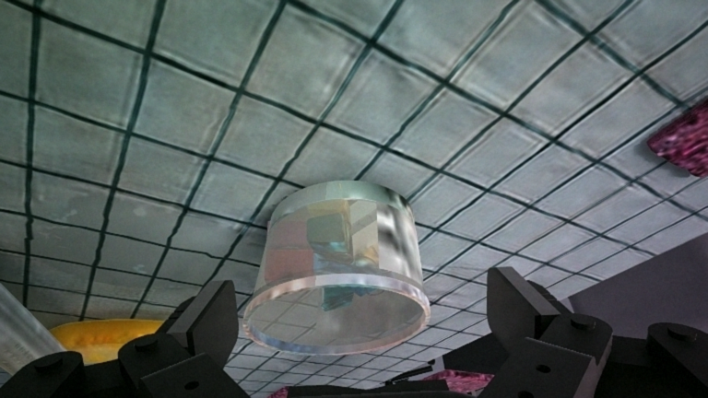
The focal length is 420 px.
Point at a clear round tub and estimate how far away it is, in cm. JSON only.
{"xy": [342, 228], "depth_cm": 21.6}
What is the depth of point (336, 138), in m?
0.214
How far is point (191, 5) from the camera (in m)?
0.156
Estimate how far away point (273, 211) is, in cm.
25.9
